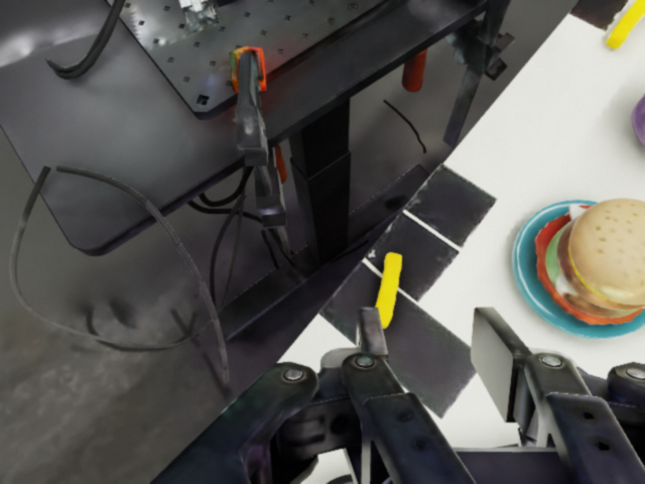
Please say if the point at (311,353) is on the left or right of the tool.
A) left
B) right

A

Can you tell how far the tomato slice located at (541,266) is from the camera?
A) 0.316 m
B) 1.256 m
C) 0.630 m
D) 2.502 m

A

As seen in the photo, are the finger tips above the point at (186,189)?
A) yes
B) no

B

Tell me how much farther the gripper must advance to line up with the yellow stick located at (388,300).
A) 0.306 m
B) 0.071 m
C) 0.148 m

C

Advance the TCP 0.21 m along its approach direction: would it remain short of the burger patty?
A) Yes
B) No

B

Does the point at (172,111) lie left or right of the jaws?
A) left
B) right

A

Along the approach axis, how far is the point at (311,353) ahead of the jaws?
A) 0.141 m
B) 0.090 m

A

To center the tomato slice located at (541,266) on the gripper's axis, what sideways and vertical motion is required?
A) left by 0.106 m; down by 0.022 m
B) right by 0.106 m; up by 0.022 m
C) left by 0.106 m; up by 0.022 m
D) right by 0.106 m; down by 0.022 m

D

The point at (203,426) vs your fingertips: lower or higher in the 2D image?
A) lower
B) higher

A

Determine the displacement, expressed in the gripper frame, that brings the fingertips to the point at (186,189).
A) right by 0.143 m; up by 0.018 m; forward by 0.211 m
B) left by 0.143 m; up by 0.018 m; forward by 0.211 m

B

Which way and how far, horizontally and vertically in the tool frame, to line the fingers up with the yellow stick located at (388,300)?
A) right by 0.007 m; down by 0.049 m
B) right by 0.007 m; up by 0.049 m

A

